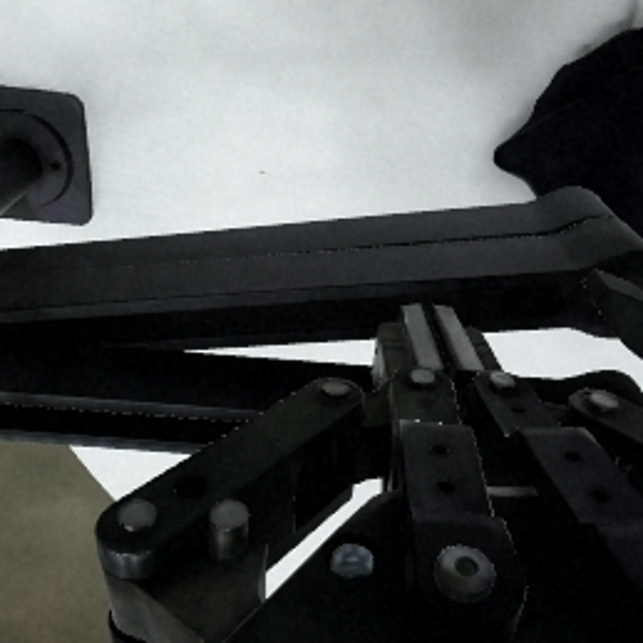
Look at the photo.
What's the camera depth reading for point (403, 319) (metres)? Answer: 0.160 m
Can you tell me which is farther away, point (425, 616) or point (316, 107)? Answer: point (316, 107)
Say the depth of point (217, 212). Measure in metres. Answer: 0.388 m
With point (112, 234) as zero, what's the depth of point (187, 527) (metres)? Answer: -0.310 m
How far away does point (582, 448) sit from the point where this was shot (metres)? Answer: 0.101 m
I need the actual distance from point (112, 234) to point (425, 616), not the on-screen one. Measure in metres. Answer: 0.367 m
